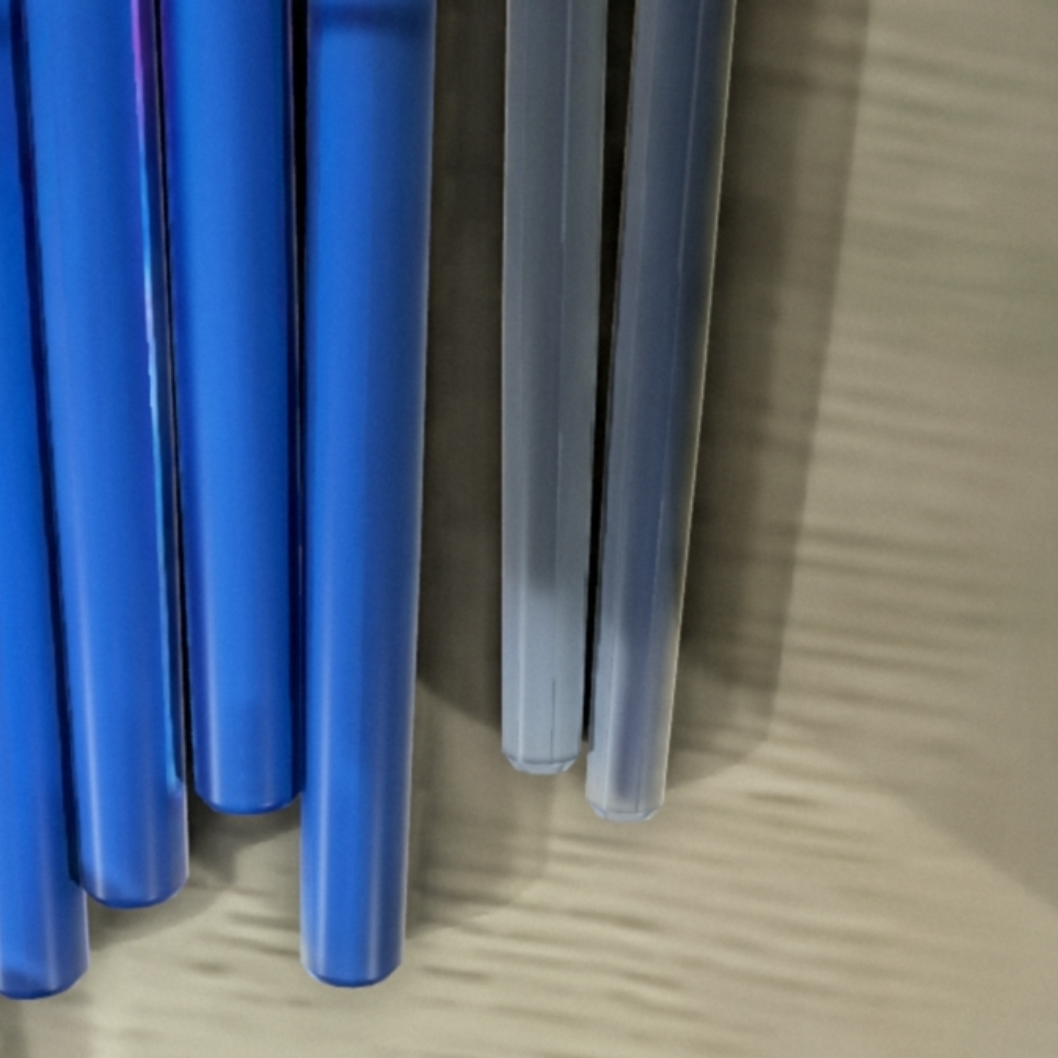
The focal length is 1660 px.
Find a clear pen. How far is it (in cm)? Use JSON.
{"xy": [650, 482], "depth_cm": 15.9}
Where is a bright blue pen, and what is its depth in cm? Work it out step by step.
Pixel: (206, 126)
Edge pixels: (175, 408), (297, 405)
Apparent span = √((297 - 175)² + (408 - 405)²) = 122 px
True span ≈ 1.1 cm
Depth = focal length × true span / apparent span = 1660 × 1.1 / 122 = 15.0 cm
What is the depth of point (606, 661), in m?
0.165
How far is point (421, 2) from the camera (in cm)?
15.0
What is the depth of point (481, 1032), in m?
0.181
